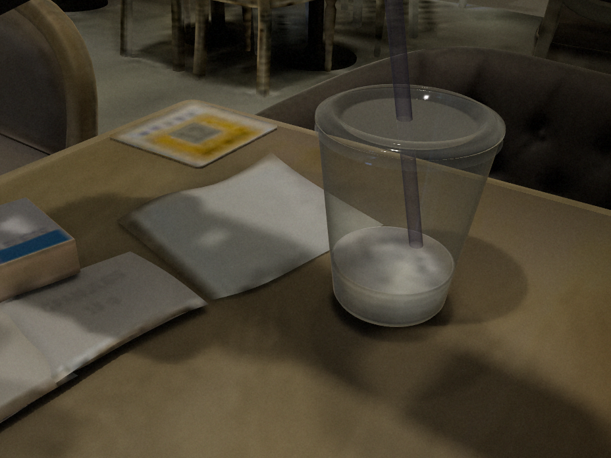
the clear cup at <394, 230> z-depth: 30.2 cm
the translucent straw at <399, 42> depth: 28.9 cm
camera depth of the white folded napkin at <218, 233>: 40.6 cm
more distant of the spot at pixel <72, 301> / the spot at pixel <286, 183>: The spot at pixel <286, 183>
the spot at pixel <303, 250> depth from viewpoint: 40.1 cm
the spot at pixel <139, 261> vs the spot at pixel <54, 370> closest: The spot at pixel <54, 370>
